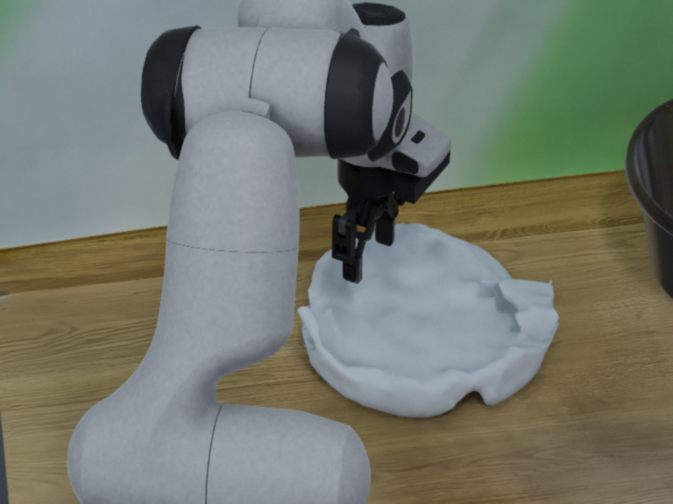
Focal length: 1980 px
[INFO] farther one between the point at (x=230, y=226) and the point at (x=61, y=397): the point at (x=61, y=397)
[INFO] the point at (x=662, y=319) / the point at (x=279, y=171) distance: 89 cm
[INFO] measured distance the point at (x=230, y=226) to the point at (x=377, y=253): 81 cm
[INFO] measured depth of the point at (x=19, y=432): 221 cm
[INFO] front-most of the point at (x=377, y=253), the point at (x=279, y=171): the point at (x=279, y=171)
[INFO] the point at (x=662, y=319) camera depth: 237 cm
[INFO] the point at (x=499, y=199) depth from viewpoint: 256 cm
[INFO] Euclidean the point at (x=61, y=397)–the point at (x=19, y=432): 7 cm
